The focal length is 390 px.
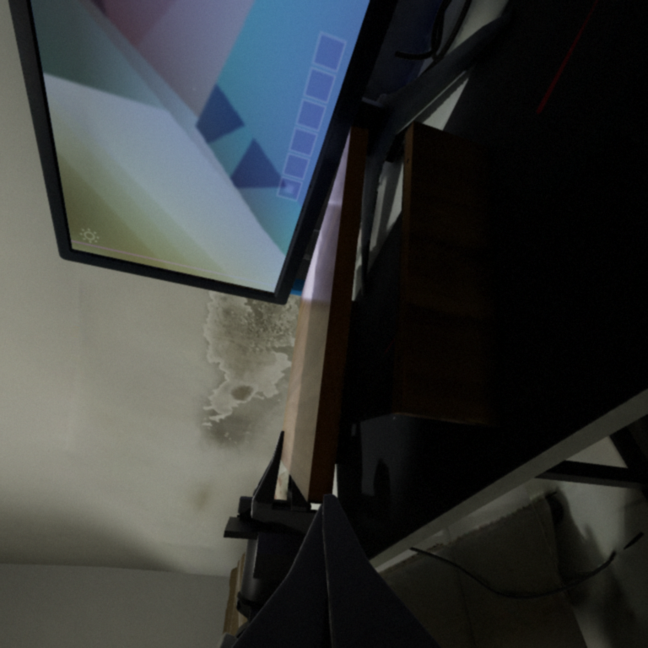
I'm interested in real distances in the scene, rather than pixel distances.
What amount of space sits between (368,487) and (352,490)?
44 mm

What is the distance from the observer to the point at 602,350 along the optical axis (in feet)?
0.590

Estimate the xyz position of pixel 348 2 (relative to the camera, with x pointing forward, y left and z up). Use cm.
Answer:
(34.3, -2.2, 28.2)

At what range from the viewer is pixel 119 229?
0.509 meters

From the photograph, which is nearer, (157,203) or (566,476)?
(157,203)

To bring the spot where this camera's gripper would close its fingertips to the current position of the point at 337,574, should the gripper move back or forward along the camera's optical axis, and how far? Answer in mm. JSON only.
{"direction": "back", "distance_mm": 40}

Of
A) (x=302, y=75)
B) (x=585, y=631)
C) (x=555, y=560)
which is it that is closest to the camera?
(x=302, y=75)

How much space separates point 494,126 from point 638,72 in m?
0.114

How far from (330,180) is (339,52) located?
0.125 m

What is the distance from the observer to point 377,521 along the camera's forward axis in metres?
0.358

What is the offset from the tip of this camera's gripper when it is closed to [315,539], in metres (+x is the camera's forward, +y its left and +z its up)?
(-0.023, 0.003, 0.007)

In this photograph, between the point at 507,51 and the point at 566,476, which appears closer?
the point at 507,51

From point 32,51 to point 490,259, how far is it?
1.463ft

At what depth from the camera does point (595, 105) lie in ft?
0.690

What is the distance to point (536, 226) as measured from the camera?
236 millimetres

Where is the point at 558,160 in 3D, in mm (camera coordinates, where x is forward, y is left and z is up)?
(228, -137, 95)

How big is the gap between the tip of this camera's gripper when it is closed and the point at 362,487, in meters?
0.323

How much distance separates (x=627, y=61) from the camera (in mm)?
196

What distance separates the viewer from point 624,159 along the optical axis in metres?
0.187

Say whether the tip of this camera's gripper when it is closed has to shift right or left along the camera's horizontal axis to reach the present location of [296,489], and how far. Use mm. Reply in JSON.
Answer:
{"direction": "left", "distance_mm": 29}

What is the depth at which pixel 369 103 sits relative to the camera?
0.447 m

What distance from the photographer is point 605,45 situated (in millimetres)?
211

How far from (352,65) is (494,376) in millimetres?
320

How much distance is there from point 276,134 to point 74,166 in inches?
9.28

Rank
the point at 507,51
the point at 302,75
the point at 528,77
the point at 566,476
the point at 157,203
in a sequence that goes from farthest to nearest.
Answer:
1. the point at 566,476
2. the point at 157,203
3. the point at 302,75
4. the point at 507,51
5. the point at 528,77

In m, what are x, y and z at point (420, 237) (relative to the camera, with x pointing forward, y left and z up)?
(0.253, -0.063, 0.056)

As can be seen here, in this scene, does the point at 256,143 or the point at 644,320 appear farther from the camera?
the point at 256,143
